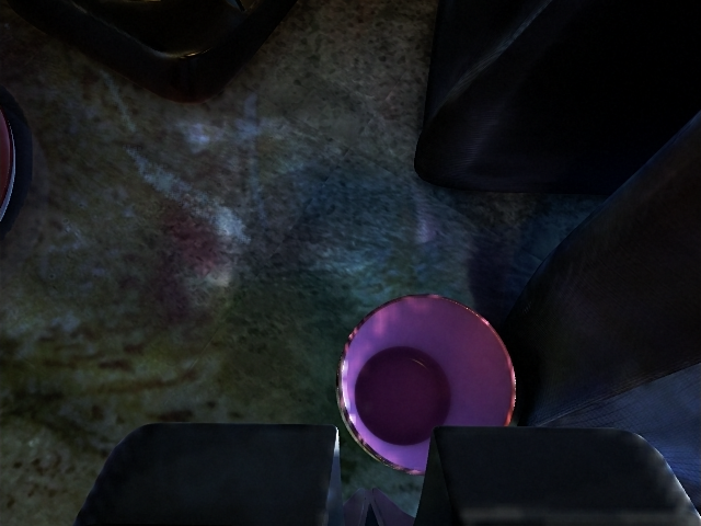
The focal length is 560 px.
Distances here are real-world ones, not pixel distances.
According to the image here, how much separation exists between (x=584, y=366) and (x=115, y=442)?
262mm

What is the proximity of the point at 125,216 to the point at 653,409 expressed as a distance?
0.342 meters

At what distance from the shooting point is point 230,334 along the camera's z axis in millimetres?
342

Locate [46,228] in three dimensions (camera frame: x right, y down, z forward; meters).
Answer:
(-0.196, -0.022, 0.359)

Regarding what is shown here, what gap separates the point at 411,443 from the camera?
0.304 metres

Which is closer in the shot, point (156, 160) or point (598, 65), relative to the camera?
point (598, 65)

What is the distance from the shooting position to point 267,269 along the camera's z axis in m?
0.356

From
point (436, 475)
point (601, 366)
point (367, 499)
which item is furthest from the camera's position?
point (601, 366)

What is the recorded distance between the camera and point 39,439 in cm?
32.0

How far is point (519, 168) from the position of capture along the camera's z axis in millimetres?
353

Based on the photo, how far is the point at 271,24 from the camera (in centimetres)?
40.3

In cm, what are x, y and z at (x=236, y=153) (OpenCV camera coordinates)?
(-7.8, -7.5, 38.0)

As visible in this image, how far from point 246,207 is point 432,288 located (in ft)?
0.435

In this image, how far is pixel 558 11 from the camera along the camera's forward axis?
9.70 inches

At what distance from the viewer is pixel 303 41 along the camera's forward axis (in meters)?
0.411

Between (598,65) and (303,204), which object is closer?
(598,65)

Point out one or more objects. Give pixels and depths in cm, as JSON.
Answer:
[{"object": "pink cup", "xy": [386, 354], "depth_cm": 32.0}]

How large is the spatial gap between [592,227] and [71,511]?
1.020 feet
